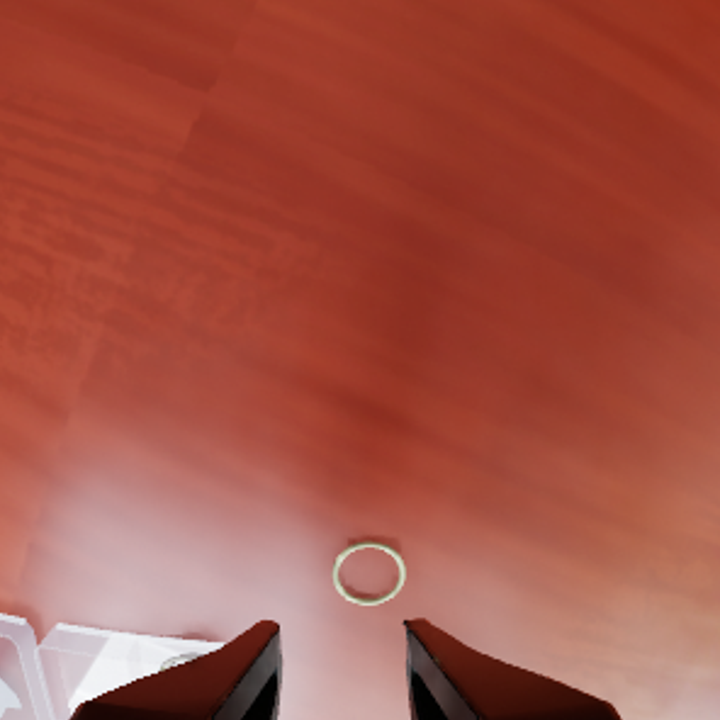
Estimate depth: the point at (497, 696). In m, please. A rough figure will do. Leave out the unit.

0.08

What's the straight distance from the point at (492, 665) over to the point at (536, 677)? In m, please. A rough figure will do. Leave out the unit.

0.01

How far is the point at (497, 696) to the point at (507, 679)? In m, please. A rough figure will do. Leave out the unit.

0.01

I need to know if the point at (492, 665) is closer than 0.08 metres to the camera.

no

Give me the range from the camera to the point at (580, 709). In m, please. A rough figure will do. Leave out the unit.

0.07

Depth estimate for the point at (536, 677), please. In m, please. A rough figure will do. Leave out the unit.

0.09

